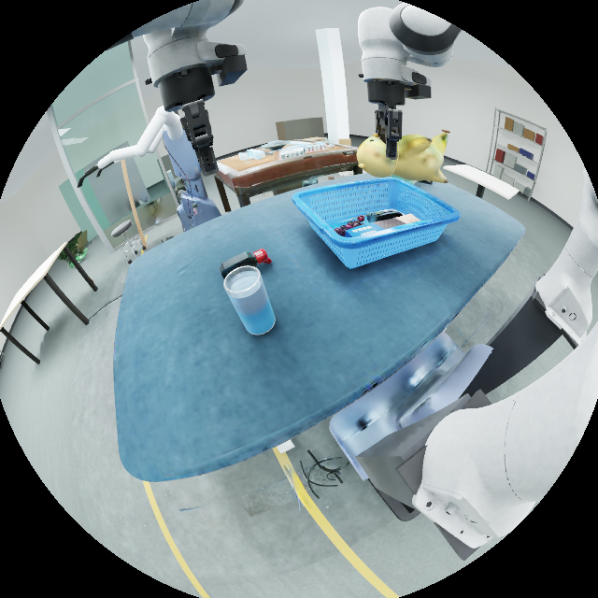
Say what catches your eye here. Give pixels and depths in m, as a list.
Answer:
- yellow toy (416, 162): 0.323 m
- blue basket (401, 242): 0.403 m
- cup (244, 279): 0.323 m

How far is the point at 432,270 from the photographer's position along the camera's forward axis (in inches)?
15.84

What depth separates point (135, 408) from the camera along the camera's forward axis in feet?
0.885

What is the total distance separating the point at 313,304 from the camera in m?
0.382

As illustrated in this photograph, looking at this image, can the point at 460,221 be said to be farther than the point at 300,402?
Yes

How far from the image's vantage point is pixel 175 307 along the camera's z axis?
16.51 inches

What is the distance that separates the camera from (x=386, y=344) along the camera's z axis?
12.25 inches

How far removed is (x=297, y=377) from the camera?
0.972 ft

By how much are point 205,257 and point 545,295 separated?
34.76 inches

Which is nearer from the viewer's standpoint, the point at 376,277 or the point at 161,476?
the point at 161,476

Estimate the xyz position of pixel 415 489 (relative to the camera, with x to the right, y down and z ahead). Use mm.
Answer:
(138, 226, 160)

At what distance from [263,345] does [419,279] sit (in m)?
0.323

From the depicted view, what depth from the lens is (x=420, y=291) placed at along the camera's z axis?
0.369 metres

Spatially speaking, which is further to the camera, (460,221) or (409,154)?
(460,221)

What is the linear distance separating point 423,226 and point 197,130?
1.333 ft

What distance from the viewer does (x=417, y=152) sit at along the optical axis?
0.308 metres

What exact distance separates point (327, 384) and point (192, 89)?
434mm

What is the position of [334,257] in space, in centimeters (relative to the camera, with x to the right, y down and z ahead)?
(7.6, -9.0, 46.1)
